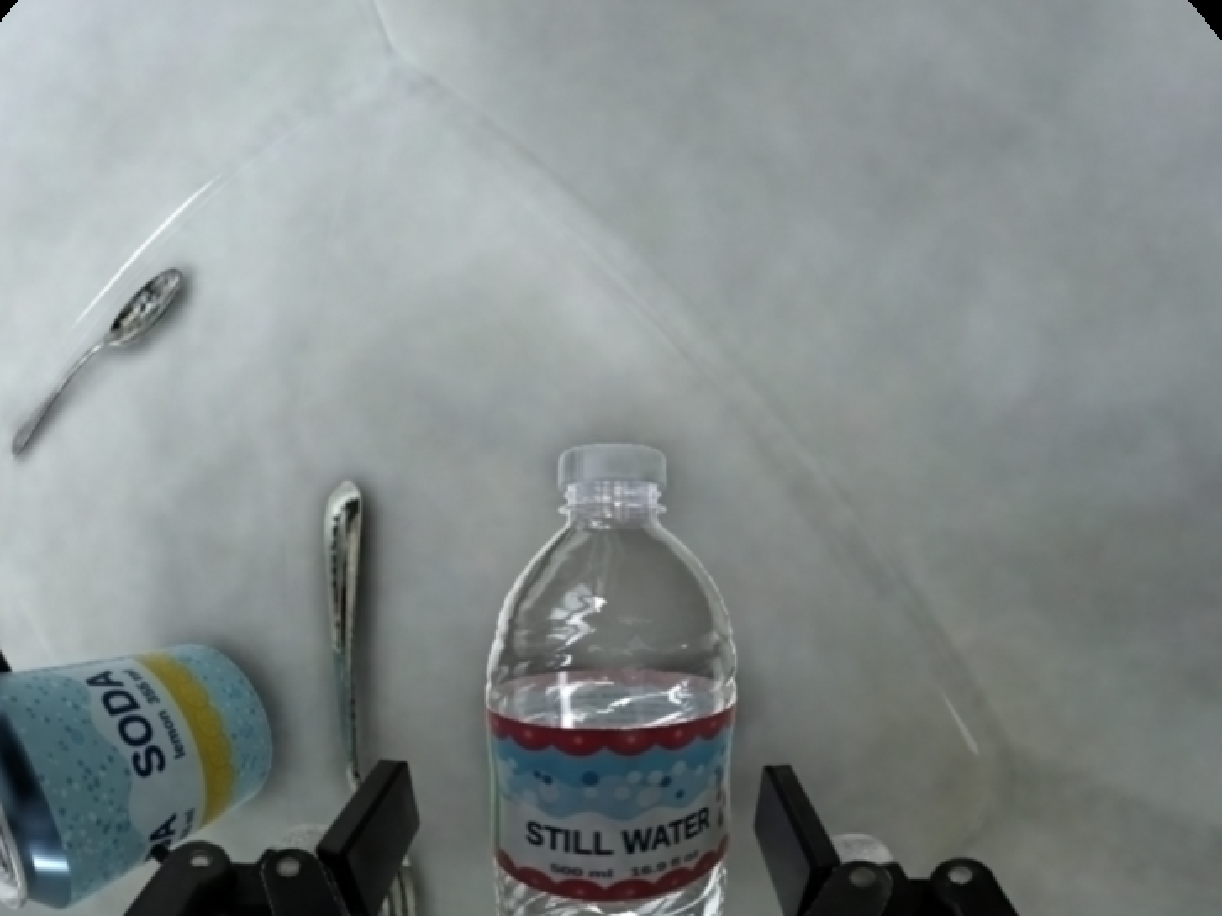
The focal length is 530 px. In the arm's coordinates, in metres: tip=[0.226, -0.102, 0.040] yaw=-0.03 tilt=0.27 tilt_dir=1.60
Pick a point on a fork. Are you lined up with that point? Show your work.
Fork: at (348, 536)
Going straight down, the gripper lands at: (586, 740)
Error right in the picture ≈ -0.080 m
Error up in the picture ≈ 0.065 m
Picture right, in the arm's axes = (cos(yaw), sin(yaw)) = (cos(-0.03), sin(-0.03)) = (1.000, -0.030)
Picture up, in the arm's axes = (-sin(yaw), cos(yaw)) = (0.030, 1.000)
Move = error right × picture right + error up × picture up = -0.080 × (1.000, -0.030) + 0.065 × (0.030, 1.000) = (-0.078, 0.067) m
New position = tip + move = (0.226, -0.102) + (-0.078, 0.067) = (0.148, -0.035) m
Length of the move = √((-0.078)² + 0.067²) = 0.103 m
Lined up (within 0.02 m)? 0.103 ≥ 0.02, so no
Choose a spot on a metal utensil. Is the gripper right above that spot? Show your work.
Metal utensil: at (162, 291)
Going straight down, the gripper lands at: (586, 740)
Error right in the picture ≈ -0.211 m
Error up in the picture ≈ 0.181 m
Picture right, in the arm's axes = (cos(yaw), sin(yaw)) = (cos(-0.03), sin(-0.03)) = (1.000, -0.030)
Picture up, in the arm's axes = (-sin(yaw), cos(yaw)) = (0.030, 1.000)
Move = error right × picture right + error up × picture up = -0.211 × (1.000, -0.030) + 0.181 × (0.030, 1.000) = (-0.206, 0.187) m
New position = tip + move = (0.226, -0.102) + (-0.206, 0.187) = (0.020, 0.085) m
Length of the move = √((-0.206)² + 0.187²) = 0.278 m
Lined up (within 0.02 m)? 0.278 ≥ 0.02, so no
